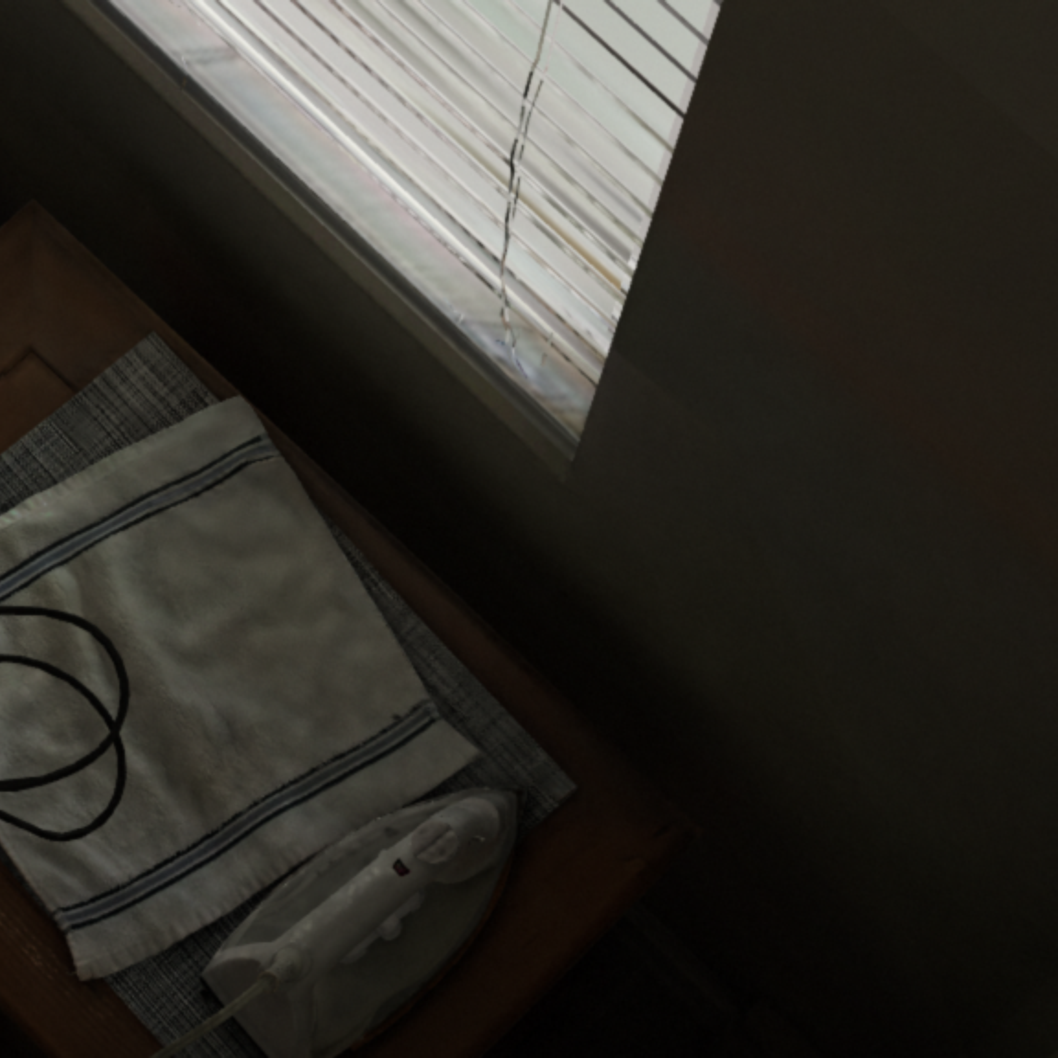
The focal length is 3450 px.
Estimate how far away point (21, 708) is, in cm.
233.8
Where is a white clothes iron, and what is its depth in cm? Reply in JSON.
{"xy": [346, 900], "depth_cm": 218.1}
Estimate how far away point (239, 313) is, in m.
2.58
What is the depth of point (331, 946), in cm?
217.2
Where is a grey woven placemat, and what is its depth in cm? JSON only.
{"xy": [100, 427], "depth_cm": 241.6}
